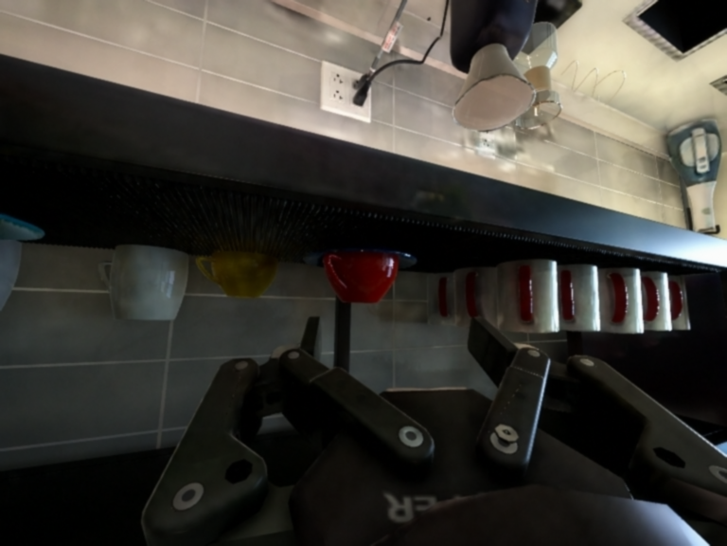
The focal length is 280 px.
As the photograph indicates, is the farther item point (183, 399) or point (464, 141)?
point (464, 141)

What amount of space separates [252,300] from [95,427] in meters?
0.272

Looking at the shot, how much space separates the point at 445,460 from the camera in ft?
0.233

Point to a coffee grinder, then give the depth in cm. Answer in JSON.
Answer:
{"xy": [483, 29], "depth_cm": 52.2}

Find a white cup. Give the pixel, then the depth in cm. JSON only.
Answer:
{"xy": [148, 285], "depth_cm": 35.3}

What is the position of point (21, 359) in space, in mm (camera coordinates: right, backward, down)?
(-466, -377, 118)

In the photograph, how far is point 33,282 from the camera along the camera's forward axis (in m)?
0.390

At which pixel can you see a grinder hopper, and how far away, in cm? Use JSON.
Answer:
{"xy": [512, 96], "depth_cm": 52.1}

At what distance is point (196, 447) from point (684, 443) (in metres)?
0.130

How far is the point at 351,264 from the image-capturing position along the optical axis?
12.15 inches

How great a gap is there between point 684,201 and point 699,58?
630mm

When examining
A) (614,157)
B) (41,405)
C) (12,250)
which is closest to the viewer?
(12,250)

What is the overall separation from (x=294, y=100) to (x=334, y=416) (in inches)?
25.23

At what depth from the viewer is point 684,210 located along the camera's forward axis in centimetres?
117.6

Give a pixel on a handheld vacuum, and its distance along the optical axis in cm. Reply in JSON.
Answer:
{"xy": [703, 156], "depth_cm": 103.1}

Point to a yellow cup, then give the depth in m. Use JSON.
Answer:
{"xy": [239, 281], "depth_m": 0.386}

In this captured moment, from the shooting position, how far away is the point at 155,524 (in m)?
0.054

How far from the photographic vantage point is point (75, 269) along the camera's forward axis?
0.409 m

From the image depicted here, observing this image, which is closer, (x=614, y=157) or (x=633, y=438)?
(x=633, y=438)

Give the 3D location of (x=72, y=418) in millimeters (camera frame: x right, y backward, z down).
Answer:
(-409, -389, 204)

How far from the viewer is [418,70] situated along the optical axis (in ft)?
2.325

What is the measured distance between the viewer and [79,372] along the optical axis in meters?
0.397
